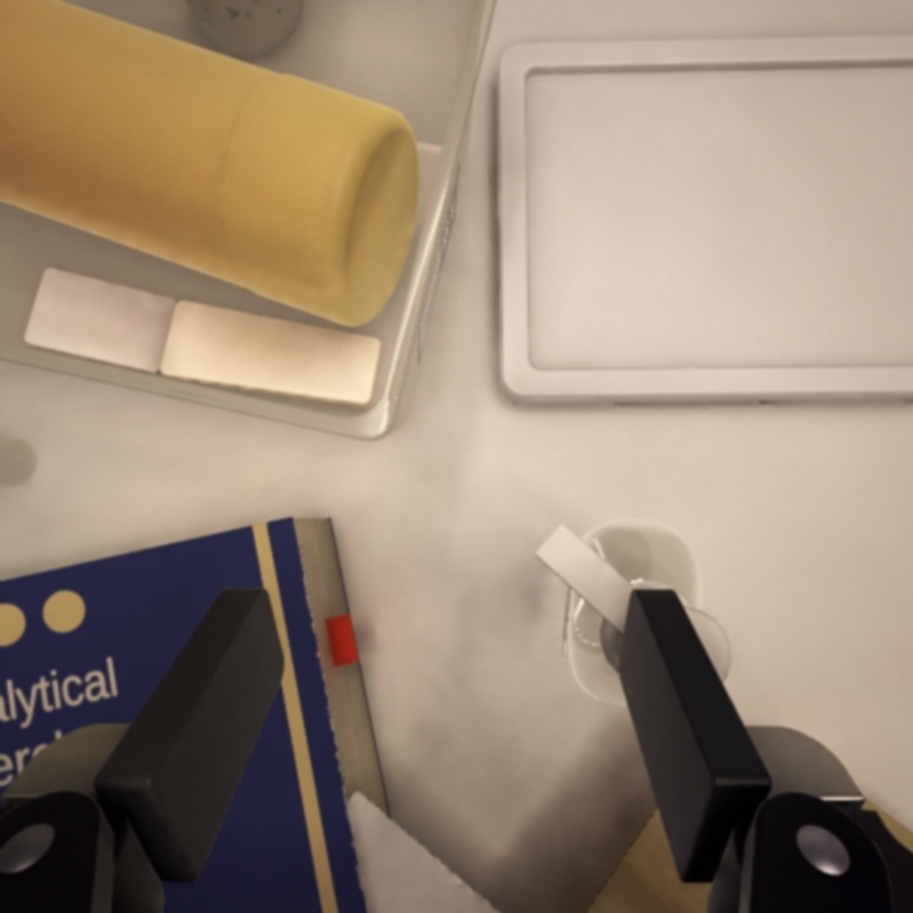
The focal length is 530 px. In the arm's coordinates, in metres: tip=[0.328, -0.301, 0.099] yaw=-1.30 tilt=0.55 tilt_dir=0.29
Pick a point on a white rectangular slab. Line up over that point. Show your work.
White rectangular slab: at (800, 206)
Spot straight below the gripper: (475, 554)
Error right in the picture ≈ 0.172 m
Error up in the picture ≈ 0.182 m
Picture right, in the arm's axes = (cos(yaw), sin(yaw)) = (cos(-1.30), sin(-1.30)) = (0.267, -0.964)
Picture up, in the arm's axes = (-sin(yaw), cos(yaw)) = (0.964, 0.267)
Move = error right × picture right + error up × picture up = 0.172 × (0.267, -0.964) + 0.182 × (0.964, 0.267) = (0.221, -0.117) m
Target = tip + move = (0.328, -0.301) + (0.221, -0.117) = (0.549, -0.418) m
Distance to move = √(0.221² + (-0.117)²) = 0.250 m
Lined up before the move (within 0.02 m)? 0.250 ≥ 0.02, so no
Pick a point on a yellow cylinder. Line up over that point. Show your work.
Yellow cylinder: at (155, 164)
Spot straight below the gripper: (475, 554)
Error right in the picture ≈ -0.122 m
Error up in the picture ≈ 0.155 m
Picture right, in the arm's axes = (cos(yaw), sin(yaw)) = (cos(-1.30), sin(-1.30)) = (0.267, -0.964)
Picture up, in the arm's axes = (-sin(yaw), cos(yaw)) = (0.964, 0.267)
Move = error right × picture right + error up × picture up = -0.122 × (0.267, -0.964) + 0.155 × (0.964, 0.267) = (0.117, 0.159) m
Target = tip + move = (0.328, -0.301) + (0.117, 0.159) = (0.445, -0.142) m
Distance to move = √(0.117² + 0.159²) = 0.197 m
Lined up before the move (within 0.02 m)? 0.197 ≥ 0.02, so no
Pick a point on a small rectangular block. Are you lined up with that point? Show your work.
Small rectangular block: at (69, 307)
Spot straight below the gripper: (475, 554)
Error right in the picture ≈ -0.217 m
Error up in the picture ≈ 0.133 m
Picture right, in the arm's axes = (cos(yaw), sin(yaw)) = (cos(-1.30), sin(-1.30)) = (0.267, -0.964)
Picture up, in the arm's axes = (-sin(yaw), cos(yaw)) = (0.964, 0.267)
Move = error right × picture right + error up × picture up = -0.217 × (0.267, -0.964) + 0.133 × (0.964, 0.267) = (0.070, 0.245) m
Target = tip + move = (0.328, -0.301) + (0.070, 0.245) = (0.398, -0.056) m
Distance to move = √(0.070² + 0.245²) = 0.255 m
Lined up (within 0.02 m)? 0.255 ≥ 0.02, so no
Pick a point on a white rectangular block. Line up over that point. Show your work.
White rectangular block: at (268, 360)
Spot straight below the gripper: (475, 554)
Error right in the picture ≈ -0.107 m
Error up in the picture ≈ 0.101 m
Picture right, in the arm's axes = (cos(yaw), sin(yaw)) = (cos(-1.30), sin(-1.30)) = (0.267, -0.964)
Picture up, in the arm's axes = (-sin(yaw), cos(yaw)) = (0.964, 0.267)
Move = error right × picture right + error up × picture up = -0.107 × (0.267, -0.964) + 0.101 × (0.964, 0.267) = (0.069, 0.130) m
Target = tip + move = (0.328, -0.301) + (0.069, 0.130) = (0.397, -0.171) m
Distance to move = √(0.069² + 0.130²) = 0.147 m
Lined up before the move (within 0.02 m)? 0.147 ≥ 0.02, so no
